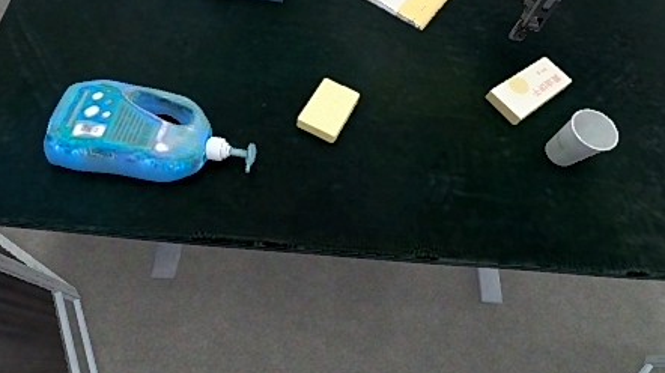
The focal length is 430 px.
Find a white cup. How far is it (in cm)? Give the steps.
Location: (587, 125)
Opposite edges: (572, 117), (587, 157)
Size in pixels = √((587 - 572)² + (157 - 117)²) = 43 px
True size ≈ 7.1 cm
Depth = focal length · true size / size in pixels = 430 · 7.1 / 43 = 71.0 cm
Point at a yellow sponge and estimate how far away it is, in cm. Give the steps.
Location: (321, 121)
Opposite edges: (310, 99), (345, 120)
Size in pixels = √((345 - 310)² + (120 - 99)²) = 41 px
True size ≈ 6.9 cm
Depth = focal length · true size / size in pixels = 430 · 6.9 / 41 = 72.4 cm
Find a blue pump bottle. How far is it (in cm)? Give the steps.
Location: (130, 145)
Opposite edges: (51, 117), (205, 146)
Size in pixels = √((205 - 51)² + (146 - 117)²) = 157 px
True size ≈ 22.0 cm
Depth = focal length · true size / size in pixels = 430 · 22.0 / 157 = 60.3 cm
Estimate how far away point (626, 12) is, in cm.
92.7
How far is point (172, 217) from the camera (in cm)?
62.8
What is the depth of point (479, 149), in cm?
73.2
